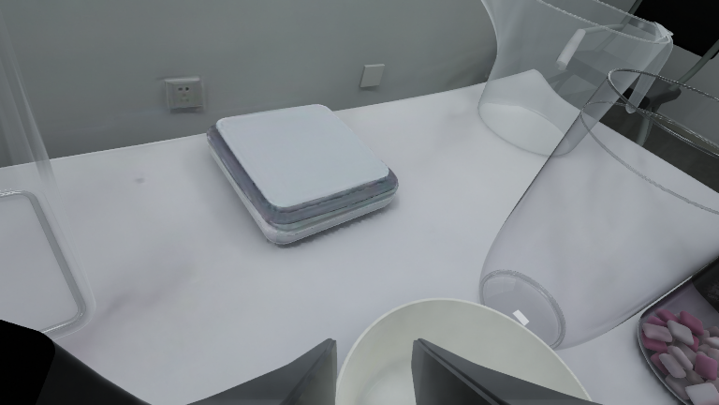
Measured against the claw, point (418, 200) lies right.
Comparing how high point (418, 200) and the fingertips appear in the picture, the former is higher.
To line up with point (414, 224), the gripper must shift right.
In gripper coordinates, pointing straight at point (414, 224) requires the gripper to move down.
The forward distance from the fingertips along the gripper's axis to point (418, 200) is 20.5 cm.
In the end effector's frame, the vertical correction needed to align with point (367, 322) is 8.2 cm down.
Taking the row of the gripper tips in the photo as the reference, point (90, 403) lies below it.
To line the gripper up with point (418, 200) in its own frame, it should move 4.6 cm to the right and 6.6 cm down.
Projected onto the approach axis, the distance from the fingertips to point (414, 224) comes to 17.5 cm.
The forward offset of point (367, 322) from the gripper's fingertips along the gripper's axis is 8.7 cm.
